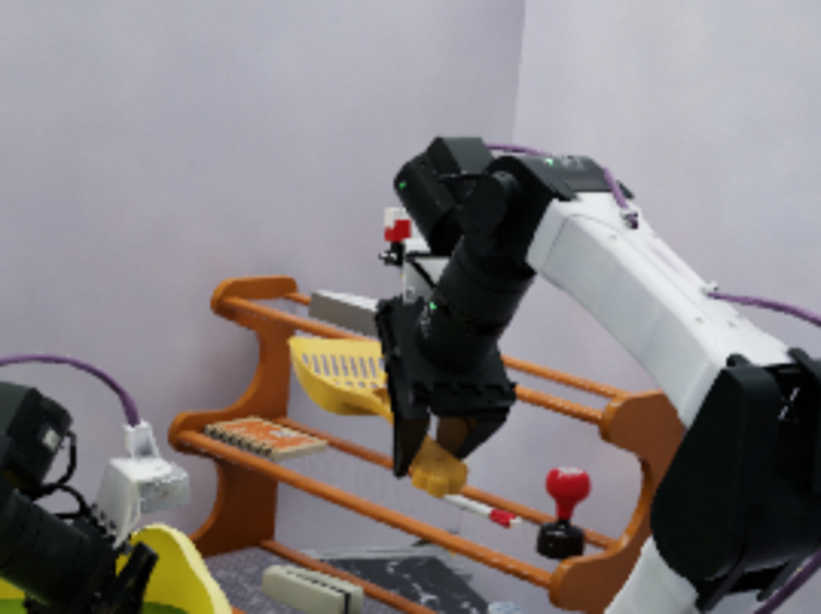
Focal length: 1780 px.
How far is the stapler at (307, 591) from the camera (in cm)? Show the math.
True size ≈ 10.5 cm
Edge pixels: (262, 576), (362, 610)
Apparent size = √((362 - 262)² + (610 - 576)²) = 106 px
Depth = focal length · true size / apparent size = 1780 · 10.5 / 106 = 176.3 cm
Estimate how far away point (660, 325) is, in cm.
105.3
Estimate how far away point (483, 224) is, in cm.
114.8
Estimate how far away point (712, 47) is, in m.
1.47
